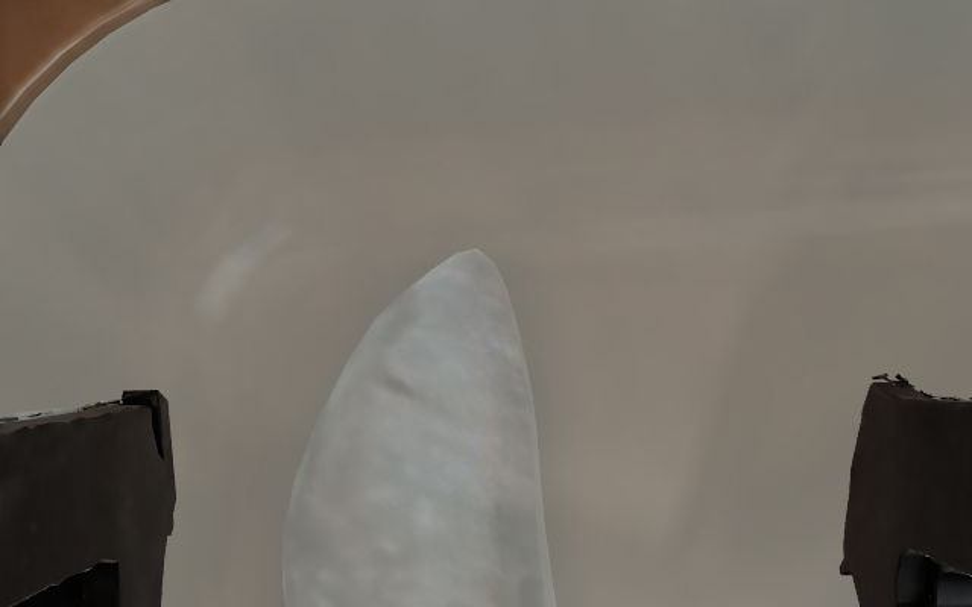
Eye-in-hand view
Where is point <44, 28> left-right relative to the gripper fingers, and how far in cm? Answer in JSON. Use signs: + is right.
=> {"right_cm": -7.0}
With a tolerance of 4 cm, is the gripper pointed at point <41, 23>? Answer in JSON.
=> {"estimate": false}
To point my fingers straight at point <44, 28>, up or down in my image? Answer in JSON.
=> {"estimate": "up"}
